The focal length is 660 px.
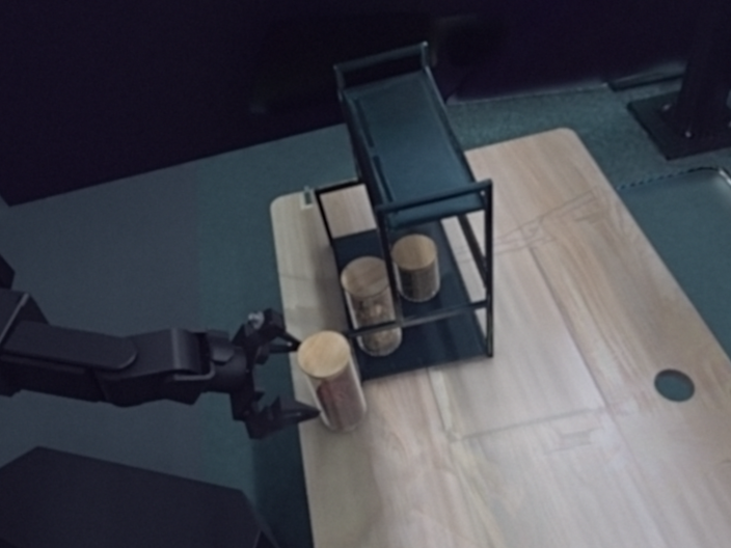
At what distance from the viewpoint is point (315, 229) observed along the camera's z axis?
1198 millimetres

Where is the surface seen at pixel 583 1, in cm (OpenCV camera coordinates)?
(64.7, -81.6, 195.6)

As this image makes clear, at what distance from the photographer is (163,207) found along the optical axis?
7.113ft

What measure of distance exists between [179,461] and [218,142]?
1121 mm

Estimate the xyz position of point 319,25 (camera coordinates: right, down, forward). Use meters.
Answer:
(-0.143, -0.769, 1.973)

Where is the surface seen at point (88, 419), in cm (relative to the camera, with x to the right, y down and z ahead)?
(-72.3, 37.9, 169.5)

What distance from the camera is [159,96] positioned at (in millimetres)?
2057

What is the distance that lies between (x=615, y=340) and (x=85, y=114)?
1.78 m

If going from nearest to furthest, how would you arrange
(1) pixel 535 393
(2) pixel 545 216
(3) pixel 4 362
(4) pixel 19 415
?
(3) pixel 4 362 → (1) pixel 535 393 → (2) pixel 545 216 → (4) pixel 19 415

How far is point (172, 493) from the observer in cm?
128.4

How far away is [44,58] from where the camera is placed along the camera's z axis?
74.33 inches

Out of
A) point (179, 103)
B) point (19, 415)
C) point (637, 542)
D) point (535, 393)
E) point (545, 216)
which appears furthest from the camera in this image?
point (179, 103)

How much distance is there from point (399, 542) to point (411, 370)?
0.24 meters

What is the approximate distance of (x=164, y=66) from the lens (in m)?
1.98

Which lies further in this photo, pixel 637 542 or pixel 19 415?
pixel 19 415

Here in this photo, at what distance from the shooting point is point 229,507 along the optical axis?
1.25 metres

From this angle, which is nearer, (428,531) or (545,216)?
(428,531)

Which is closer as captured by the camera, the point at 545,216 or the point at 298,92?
the point at 545,216

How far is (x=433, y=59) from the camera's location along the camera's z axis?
213.2 centimetres

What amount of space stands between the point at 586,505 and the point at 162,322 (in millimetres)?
1334

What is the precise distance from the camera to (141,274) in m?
1.99

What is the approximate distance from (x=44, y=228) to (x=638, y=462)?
6.559ft

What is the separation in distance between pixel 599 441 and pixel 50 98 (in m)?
1.87
